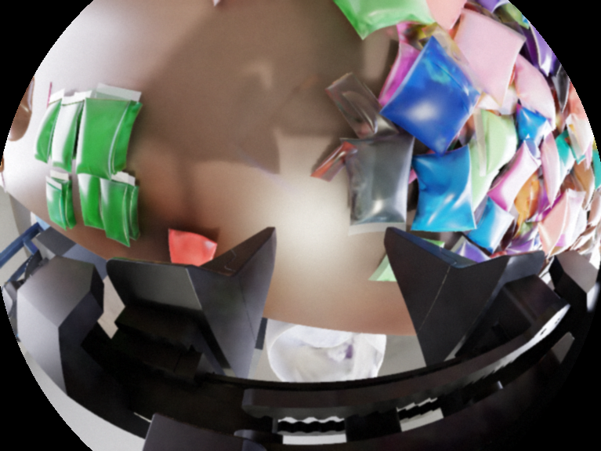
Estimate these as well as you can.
1. Which object lies further away from the lens, the spot at pixel (289,370) or the grey bag @ (392,154)?
The spot at pixel (289,370).
2. Which object lies further away from the lens, the small bright blue bag @ (437,193) or the spot at pixel (315,246)?
The spot at pixel (315,246).
3. From the grey bag @ (392,154), how far is the spot at pixel (441,203)?
~4.9 cm.
4. Let me know the depth of the green bag @ (103,120).
~9.6 cm.
5. Do you think the spot at pixel (489,252) or the spot at pixel (441,203) is closer to the camera?
The spot at pixel (441,203).
